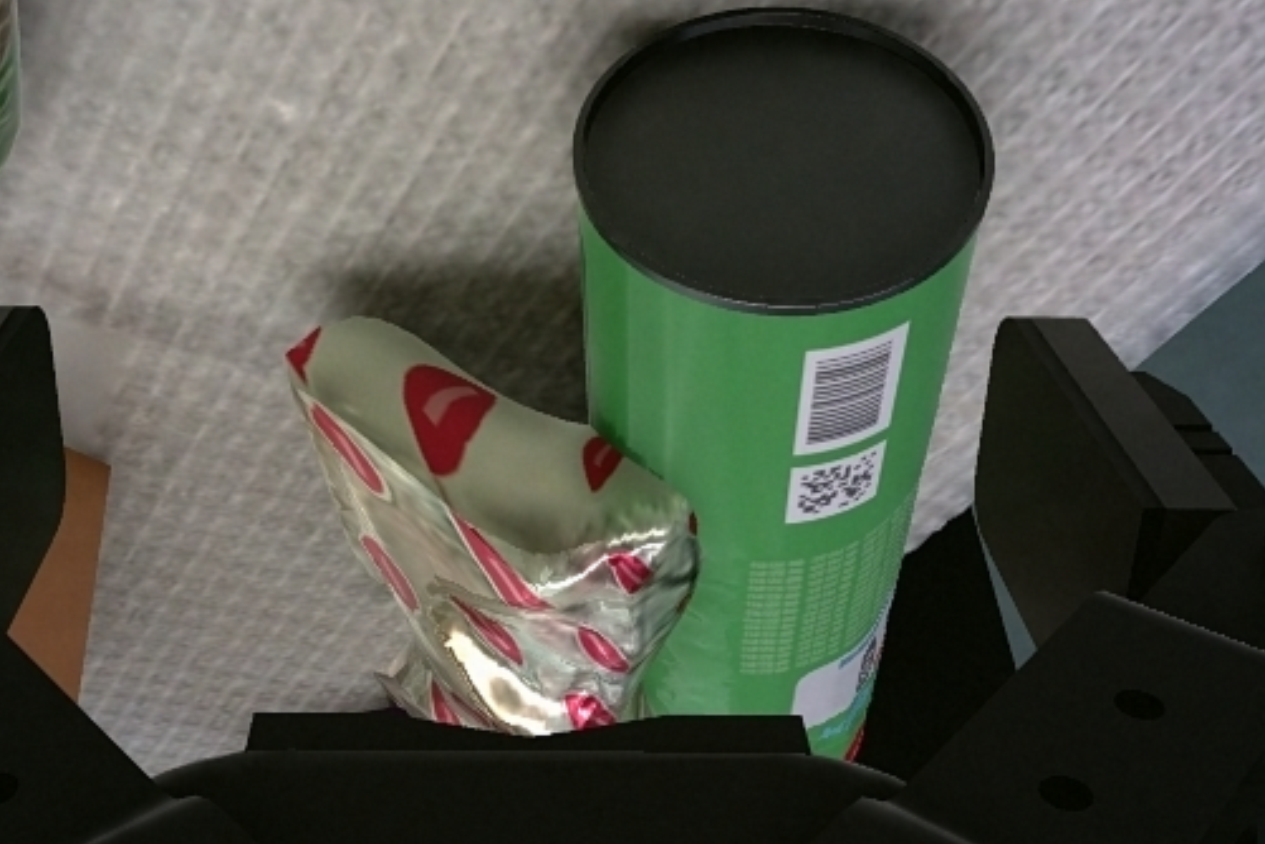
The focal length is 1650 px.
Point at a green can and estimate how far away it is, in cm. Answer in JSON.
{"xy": [844, 233], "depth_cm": 26.2}
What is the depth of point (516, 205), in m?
0.328
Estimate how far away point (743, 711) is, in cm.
36.2
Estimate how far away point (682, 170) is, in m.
0.272
